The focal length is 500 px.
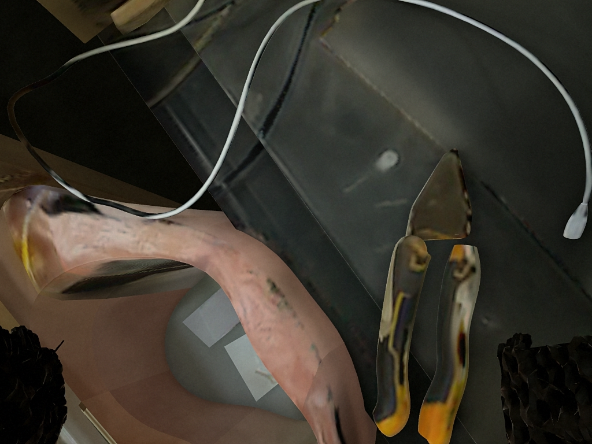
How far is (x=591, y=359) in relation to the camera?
2.47 inches

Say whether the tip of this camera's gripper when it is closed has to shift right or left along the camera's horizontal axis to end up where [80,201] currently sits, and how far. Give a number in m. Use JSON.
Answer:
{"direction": "left", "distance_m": 0.139}

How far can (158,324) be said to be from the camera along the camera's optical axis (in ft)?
1.590

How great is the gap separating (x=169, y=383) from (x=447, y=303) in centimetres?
30.3

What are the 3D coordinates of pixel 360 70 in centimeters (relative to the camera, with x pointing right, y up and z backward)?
(4.3, 10.1, -33.2)

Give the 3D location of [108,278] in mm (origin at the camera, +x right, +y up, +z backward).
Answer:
(-137, -42, -364)

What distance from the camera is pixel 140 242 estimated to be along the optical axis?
31.9 cm

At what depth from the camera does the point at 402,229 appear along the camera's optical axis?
320mm

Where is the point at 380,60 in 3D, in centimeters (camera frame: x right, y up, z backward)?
(5.6, 10.8, -33.2)

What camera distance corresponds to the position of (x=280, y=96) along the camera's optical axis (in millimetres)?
333

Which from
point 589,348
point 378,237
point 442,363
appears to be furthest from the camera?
point 378,237

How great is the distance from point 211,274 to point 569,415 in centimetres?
26.3

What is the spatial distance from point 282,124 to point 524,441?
0.275 metres

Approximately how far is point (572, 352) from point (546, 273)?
27.7 cm

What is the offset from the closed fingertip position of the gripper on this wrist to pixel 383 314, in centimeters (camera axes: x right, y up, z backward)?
(5.6, -2.7, -21.4)

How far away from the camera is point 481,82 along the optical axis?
32.7 centimetres

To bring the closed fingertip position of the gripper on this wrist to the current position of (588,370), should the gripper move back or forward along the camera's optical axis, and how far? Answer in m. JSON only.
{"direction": "back", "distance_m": 0.027}

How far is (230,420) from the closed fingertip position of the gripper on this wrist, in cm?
39.4

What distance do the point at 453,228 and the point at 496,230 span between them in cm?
3.2

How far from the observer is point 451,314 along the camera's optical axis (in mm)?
292

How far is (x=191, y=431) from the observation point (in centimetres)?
41.2

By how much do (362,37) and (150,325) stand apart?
31.9cm

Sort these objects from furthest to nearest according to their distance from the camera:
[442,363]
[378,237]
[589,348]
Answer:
[378,237] > [442,363] > [589,348]

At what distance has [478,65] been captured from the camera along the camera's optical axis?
0.328 metres

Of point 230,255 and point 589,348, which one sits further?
point 230,255

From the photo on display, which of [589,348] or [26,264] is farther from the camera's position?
[26,264]
